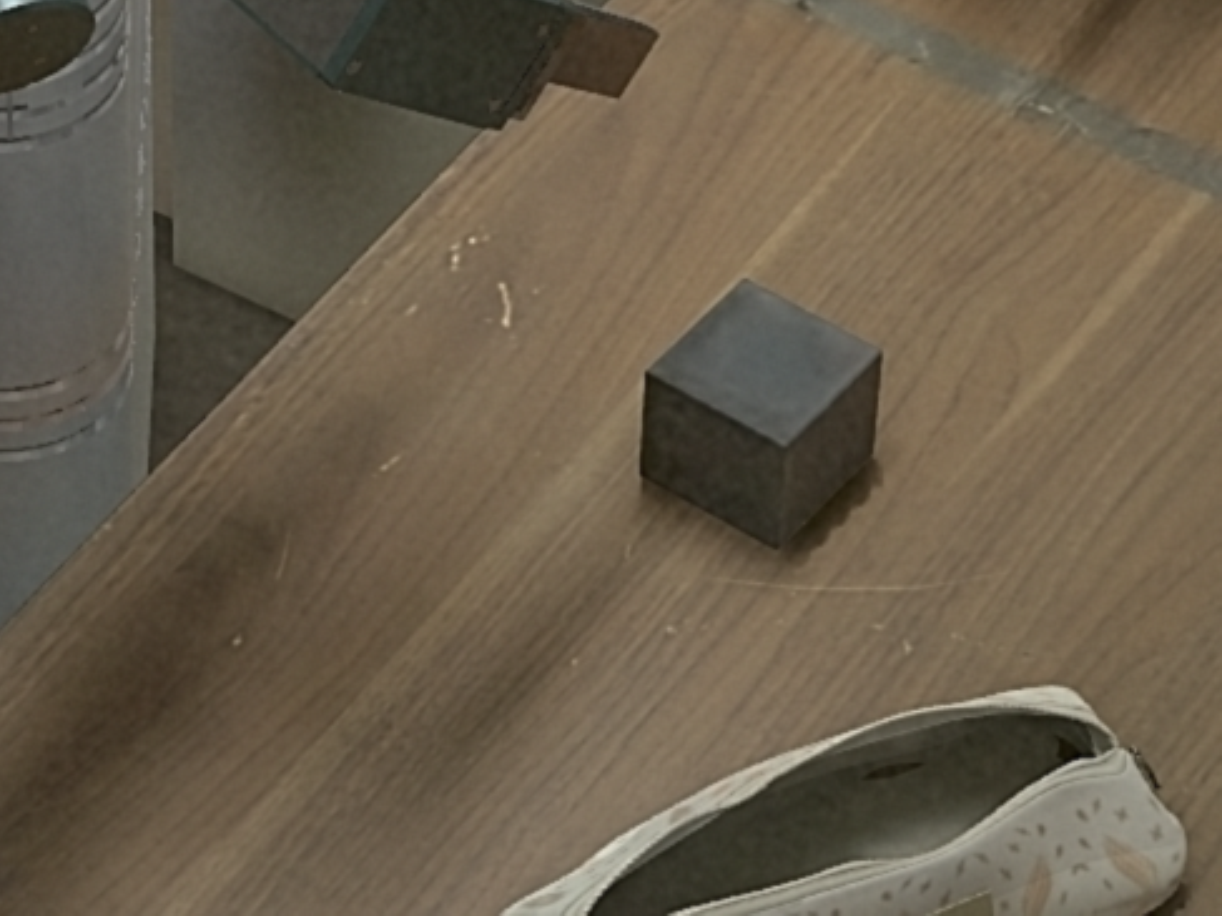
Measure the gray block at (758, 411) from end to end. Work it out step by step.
Physical size ≈ 7.2 cm
Edges: (704, 511), (813, 313)
Apparent size = √((813 − 704)² + (511 − 313)²) = 226 px
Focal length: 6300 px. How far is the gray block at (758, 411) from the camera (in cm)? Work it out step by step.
Distance from the camera = focal length × physical size / apparent size = 6300 × 7.2 / 226 = 200.7 cm
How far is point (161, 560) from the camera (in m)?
2.004
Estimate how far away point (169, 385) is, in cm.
329.1
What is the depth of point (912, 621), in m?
1.984
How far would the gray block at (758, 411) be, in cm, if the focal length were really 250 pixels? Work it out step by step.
Distance from the camera = focal length × physical size / apparent size = 250 × 7.2 / 226 = 8.0 cm
